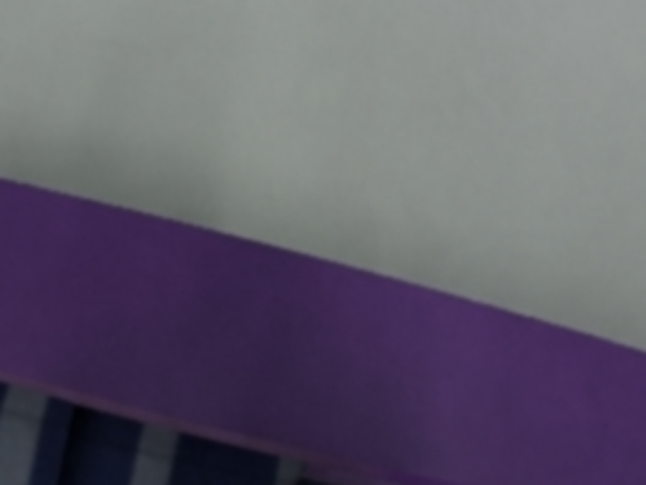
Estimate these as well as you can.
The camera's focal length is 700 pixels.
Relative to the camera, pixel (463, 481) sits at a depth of 76 mm.
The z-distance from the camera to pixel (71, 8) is 160 mm.
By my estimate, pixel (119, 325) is 74 mm from the camera.
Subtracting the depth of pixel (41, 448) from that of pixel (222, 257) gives -29 mm.
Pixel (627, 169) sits 176 mm from the camera.
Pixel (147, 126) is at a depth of 154 mm.
